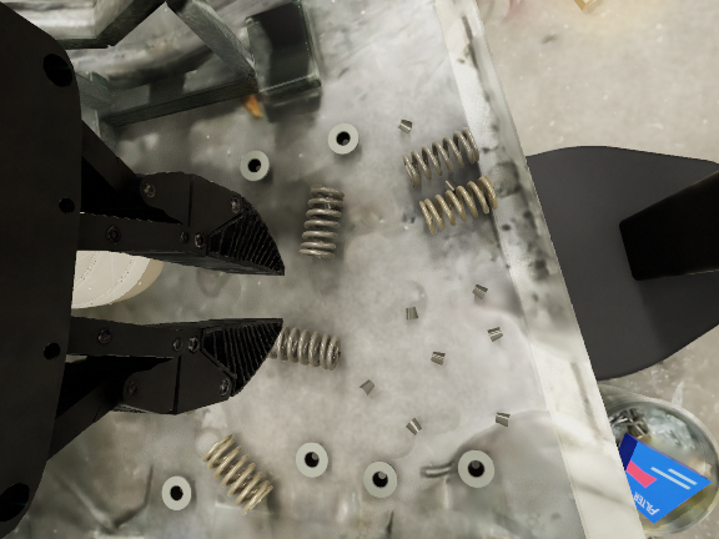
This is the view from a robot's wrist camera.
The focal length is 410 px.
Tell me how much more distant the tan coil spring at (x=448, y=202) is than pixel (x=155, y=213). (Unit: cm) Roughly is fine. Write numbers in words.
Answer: Eighteen centimetres
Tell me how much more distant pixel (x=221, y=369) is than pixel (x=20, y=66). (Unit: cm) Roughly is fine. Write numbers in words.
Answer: Eight centimetres
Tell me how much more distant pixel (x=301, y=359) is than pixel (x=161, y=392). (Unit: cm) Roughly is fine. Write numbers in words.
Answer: Eighteen centimetres
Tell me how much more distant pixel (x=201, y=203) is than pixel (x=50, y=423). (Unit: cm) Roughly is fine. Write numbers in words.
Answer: Six centimetres
